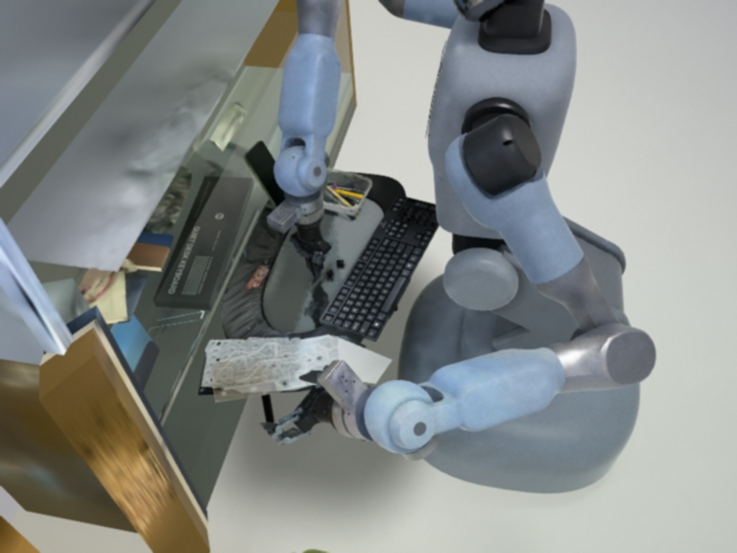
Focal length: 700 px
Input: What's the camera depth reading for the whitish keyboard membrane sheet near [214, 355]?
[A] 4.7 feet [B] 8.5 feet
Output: [A] 4.7 feet
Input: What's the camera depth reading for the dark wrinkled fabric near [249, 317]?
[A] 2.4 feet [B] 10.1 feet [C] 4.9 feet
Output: [C] 4.9 feet
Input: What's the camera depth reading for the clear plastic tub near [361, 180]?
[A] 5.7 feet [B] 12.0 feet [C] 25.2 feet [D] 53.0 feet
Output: [A] 5.7 feet
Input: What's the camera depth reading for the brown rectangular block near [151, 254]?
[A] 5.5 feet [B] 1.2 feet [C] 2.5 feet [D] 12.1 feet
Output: [A] 5.5 feet
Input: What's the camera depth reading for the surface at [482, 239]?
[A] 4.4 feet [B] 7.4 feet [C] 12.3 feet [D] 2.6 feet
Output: [A] 4.4 feet
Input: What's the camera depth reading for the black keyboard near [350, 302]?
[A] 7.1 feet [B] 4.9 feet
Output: [B] 4.9 feet
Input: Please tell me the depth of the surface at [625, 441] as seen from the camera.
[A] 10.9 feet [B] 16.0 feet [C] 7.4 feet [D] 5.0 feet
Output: [D] 5.0 feet
